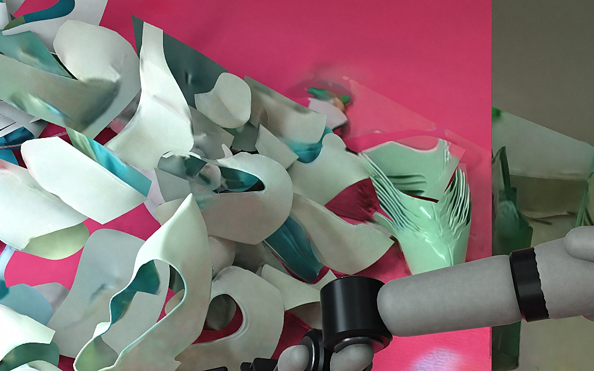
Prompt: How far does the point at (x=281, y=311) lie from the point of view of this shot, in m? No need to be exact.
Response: ~1.1 m

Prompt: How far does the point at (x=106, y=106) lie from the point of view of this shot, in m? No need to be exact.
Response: ~1.3 m

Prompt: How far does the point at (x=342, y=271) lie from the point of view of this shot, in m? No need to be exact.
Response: ~1.3 m

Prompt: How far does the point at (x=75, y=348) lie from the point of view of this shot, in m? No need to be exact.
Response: ~1.0 m

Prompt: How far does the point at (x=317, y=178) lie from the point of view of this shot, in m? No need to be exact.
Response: ~1.4 m

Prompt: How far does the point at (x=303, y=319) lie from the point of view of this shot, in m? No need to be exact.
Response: ~1.2 m

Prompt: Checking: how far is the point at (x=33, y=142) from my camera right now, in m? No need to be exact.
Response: ~1.1 m

